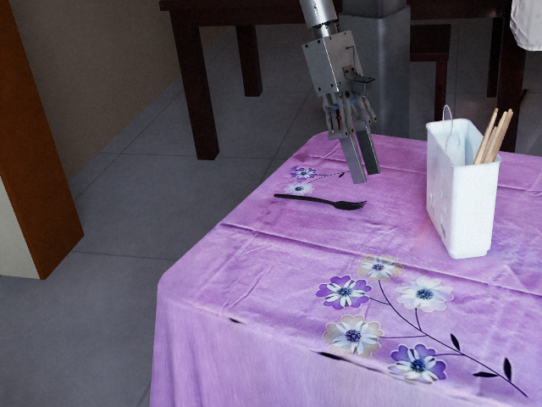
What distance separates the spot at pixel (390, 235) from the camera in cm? 98 centimetres
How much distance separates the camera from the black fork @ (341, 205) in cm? 107 centimetres
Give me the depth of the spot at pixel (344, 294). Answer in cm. 87 centimetres
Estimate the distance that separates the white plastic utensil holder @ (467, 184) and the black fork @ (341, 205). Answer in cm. 28 centimetres
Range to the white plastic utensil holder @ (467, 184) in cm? 84 centimetres
